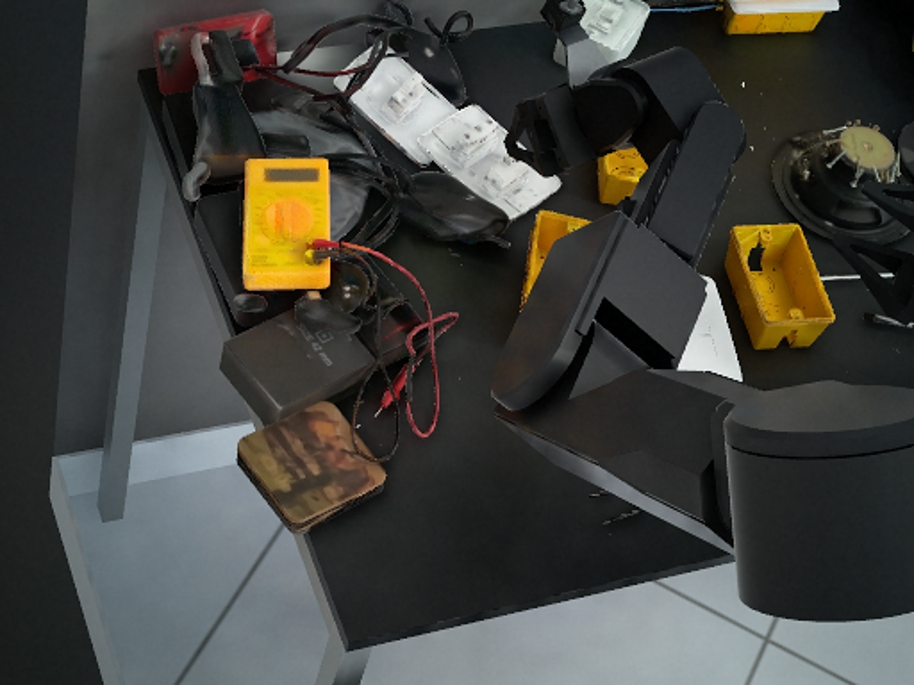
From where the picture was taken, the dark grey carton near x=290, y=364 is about 1.65 metres away.
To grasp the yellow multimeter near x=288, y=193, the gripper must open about 0.07 metres.
